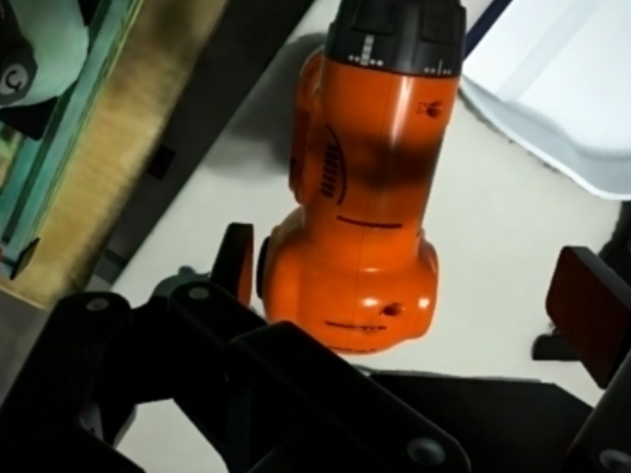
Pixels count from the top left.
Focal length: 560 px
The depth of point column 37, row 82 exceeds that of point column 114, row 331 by 36.3 cm.
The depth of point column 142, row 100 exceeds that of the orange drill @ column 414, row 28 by 39.3 cm.
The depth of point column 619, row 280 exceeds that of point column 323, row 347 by 4.6 cm.
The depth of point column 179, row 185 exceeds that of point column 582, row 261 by 123.1 cm.
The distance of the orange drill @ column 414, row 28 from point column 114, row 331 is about 13.1 cm.
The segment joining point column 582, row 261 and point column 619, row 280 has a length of 1.1 cm.
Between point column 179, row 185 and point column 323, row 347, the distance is 133.6 cm.
